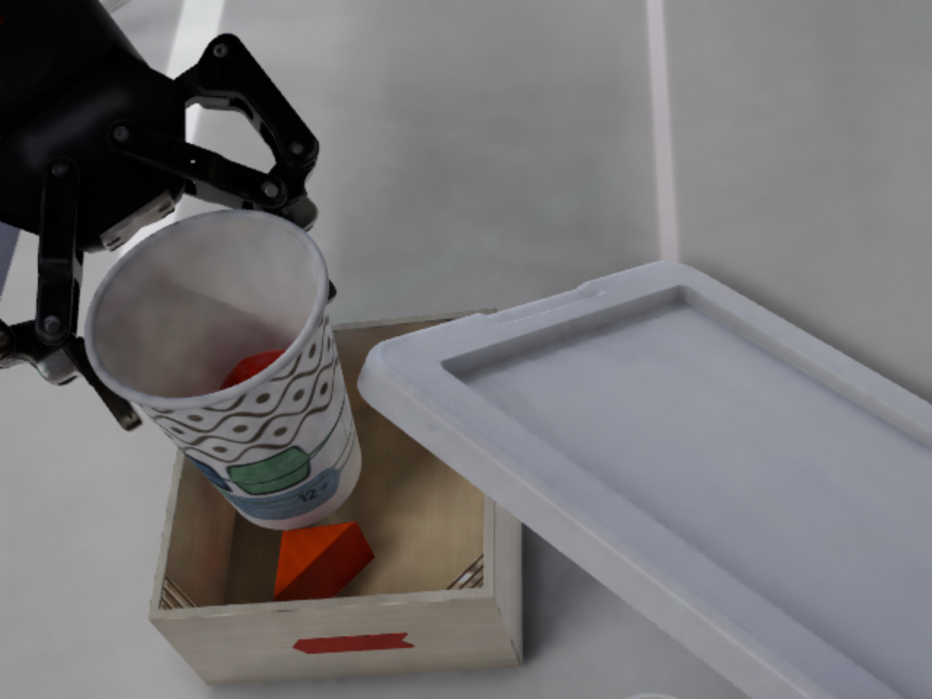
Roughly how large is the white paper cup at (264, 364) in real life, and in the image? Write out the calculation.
Actual size ≈ 12.4 cm
Edges: (136, 243), (361, 456)
Apparent size = √((361 − 136)² + (456 − 243)²) = 310 px
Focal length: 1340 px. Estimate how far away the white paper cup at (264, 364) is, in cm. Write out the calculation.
Depth = focal length × actual size ÷ apparent size = 1340 × 12.4 ÷ 310 = 53.6 cm
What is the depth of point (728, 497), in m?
0.459
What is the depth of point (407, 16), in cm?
77.4
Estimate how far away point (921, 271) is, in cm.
60.2
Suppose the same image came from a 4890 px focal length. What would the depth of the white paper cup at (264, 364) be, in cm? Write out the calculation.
Depth = focal length × actual size ÷ apparent size = 4890 × 12.4 ÷ 310 = 195.6 cm
